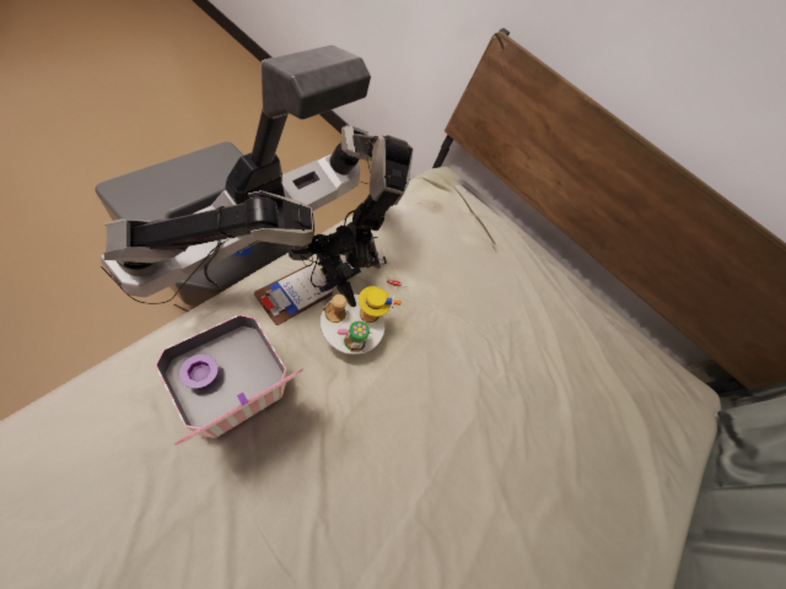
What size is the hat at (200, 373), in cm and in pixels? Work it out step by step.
True size ≈ 7.5 cm
Edges: (186, 359), (209, 382)
Size in pixels = sqrt((209 - 186)^2 + (382 - 359)^2) = 33 px
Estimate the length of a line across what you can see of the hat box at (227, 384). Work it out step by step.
True size ≈ 22.6 cm
Edges: (203, 331), (244, 419)
Size in pixels = sqrt((244 - 203)^2 + (419 - 331)^2) = 97 px
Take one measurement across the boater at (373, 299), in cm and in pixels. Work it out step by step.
True size ≈ 8.8 cm
Edges: (363, 289), (386, 312)
Size in pixels = sqrt((386 - 363)^2 + (312 - 289)^2) = 33 px
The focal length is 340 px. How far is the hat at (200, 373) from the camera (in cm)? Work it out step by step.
Depth = focal length * true size / size in pixels = 340 * 7.5 / 33 = 77.3 cm
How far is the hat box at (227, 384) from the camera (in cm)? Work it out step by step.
Depth = focal length * true size / size in pixels = 340 * 22.6 / 97 = 79.2 cm
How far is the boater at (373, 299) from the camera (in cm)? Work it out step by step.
Depth = focal length * true size / size in pixels = 340 * 8.8 / 33 = 90.7 cm
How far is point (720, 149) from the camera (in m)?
1.016
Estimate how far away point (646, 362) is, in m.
1.288
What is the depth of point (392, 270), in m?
1.173
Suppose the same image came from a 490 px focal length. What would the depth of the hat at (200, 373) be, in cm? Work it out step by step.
Depth = focal length * true size / size in pixels = 490 * 7.5 / 33 = 111.4 cm
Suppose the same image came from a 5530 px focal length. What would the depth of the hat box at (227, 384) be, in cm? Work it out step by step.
Depth = focal length * true size / size in pixels = 5530 * 22.6 / 97 = 1288.4 cm
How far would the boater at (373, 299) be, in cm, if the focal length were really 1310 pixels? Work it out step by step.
Depth = focal length * true size / size in pixels = 1310 * 8.8 / 33 = 349.3 cm
